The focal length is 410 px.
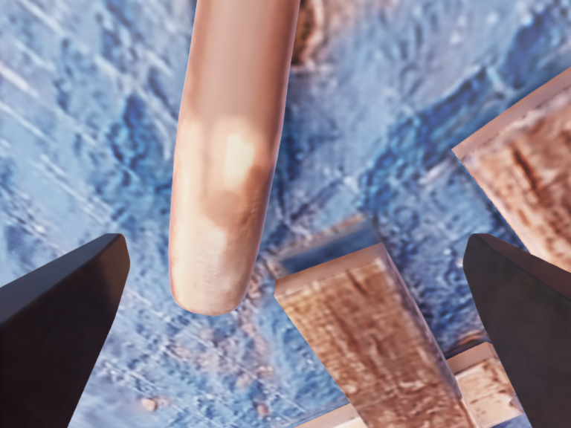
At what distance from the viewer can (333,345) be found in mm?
176

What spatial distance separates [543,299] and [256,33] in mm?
89

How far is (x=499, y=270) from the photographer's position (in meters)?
0.09

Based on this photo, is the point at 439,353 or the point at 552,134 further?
the point at 439,353

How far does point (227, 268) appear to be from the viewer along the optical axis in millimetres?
139

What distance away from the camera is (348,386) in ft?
0.62

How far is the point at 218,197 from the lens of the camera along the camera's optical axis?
0.12 meters

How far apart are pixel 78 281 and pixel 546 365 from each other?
91 mm

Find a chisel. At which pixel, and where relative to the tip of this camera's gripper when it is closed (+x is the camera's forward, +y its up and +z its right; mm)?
[210,166], offset (16, 24, -25)

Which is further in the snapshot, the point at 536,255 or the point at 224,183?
the point at 536,255

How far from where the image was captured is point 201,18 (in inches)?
4.27

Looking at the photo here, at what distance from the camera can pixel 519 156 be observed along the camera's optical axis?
13.8cm

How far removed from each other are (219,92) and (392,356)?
133mm

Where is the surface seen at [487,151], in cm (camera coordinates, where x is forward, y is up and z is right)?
(13.7, 2.1, 6.8)

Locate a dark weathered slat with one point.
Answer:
(383, 331)

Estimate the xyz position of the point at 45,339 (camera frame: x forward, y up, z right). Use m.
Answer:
(0.072, -0.022, -0.043)

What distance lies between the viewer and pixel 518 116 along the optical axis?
0.13 metres

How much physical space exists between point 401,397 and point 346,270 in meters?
0.08

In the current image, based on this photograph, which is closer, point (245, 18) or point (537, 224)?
point (245, 18)
